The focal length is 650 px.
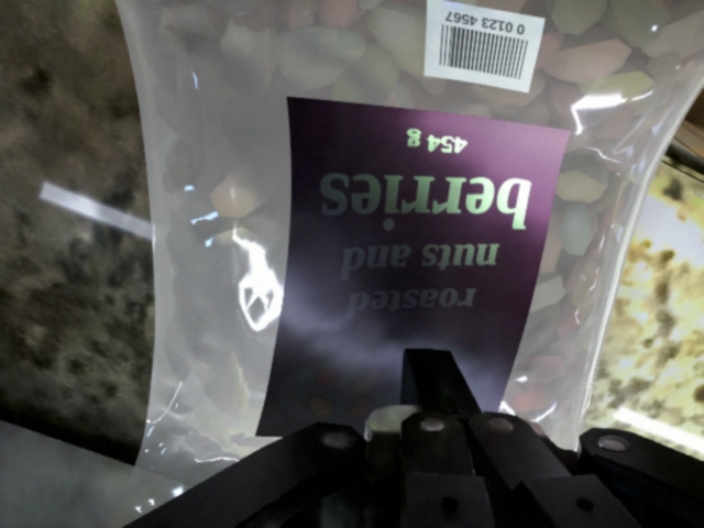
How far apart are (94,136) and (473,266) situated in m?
0.12

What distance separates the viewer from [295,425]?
0.631 feet

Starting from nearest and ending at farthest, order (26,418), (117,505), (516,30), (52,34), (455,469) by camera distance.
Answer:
(455,469) < (516,30) < (52,34) < (117,505) < (26,418)

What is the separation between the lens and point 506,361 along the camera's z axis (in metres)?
0.18

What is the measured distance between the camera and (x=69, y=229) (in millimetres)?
213

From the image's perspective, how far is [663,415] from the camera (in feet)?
0.90

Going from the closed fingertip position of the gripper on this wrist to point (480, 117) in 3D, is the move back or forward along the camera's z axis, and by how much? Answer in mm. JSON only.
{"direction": "back", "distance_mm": 20}

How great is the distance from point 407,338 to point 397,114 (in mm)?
61

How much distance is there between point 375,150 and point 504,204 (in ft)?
0.12

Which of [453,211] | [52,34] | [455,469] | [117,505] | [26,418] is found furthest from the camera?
[26,418]

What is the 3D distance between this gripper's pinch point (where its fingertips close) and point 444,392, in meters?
0.03

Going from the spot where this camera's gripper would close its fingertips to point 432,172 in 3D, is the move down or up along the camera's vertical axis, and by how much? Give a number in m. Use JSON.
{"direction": "up", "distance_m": 0.052}

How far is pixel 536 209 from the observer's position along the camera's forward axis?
0.16m

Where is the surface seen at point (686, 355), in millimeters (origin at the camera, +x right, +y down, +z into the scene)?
(132, 36, 256)

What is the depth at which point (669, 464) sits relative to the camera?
0.358 ft

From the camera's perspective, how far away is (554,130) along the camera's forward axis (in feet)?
0.50

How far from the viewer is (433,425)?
0.385 feet

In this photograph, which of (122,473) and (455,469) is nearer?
(455,469)

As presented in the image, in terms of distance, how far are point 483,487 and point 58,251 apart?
6.83 inches

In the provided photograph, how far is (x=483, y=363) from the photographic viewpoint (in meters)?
0.18

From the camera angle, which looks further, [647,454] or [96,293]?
[96,293]

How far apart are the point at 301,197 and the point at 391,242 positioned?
1.02 inches

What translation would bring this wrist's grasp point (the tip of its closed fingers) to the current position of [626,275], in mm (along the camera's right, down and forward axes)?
(81, -26, 69)

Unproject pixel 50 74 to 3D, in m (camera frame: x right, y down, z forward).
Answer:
(-0.087, -0.054, 0.187)

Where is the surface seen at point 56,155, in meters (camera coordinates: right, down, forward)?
(-0.090, -0.033, 0.200)

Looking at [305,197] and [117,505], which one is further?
[117,505]

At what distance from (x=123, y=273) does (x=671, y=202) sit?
0.618 feet
